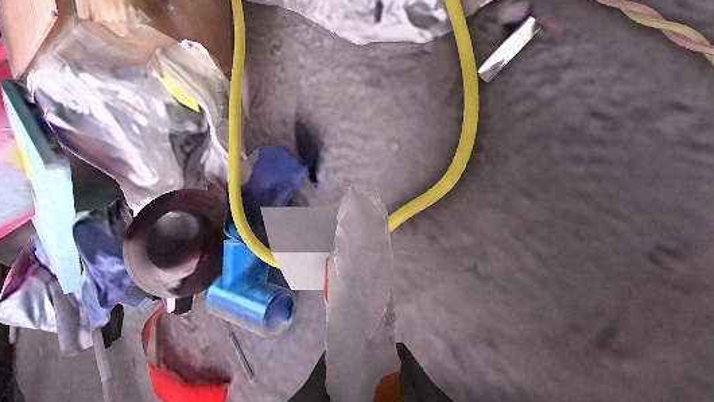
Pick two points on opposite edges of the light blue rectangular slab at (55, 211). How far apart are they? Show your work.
Physical size ≈ 18.8 cm
Edges: (25, 83), (74, 291)
Size in the image = √((74 - 25)² + (291 - 83)²) = 214 px
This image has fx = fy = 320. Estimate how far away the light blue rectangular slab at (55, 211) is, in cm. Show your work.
Distance = focal length · physical size / size in the image = 320 · 18.8 / 214 = 28.1 cm
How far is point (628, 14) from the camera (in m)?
0.145
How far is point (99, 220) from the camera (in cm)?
25.8
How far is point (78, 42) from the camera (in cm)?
20.1
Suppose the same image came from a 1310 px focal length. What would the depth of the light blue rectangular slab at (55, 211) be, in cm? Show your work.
Distance = focal length · physical size / size in the image = 1310 · 18.8 / 214 = 115.1 cm
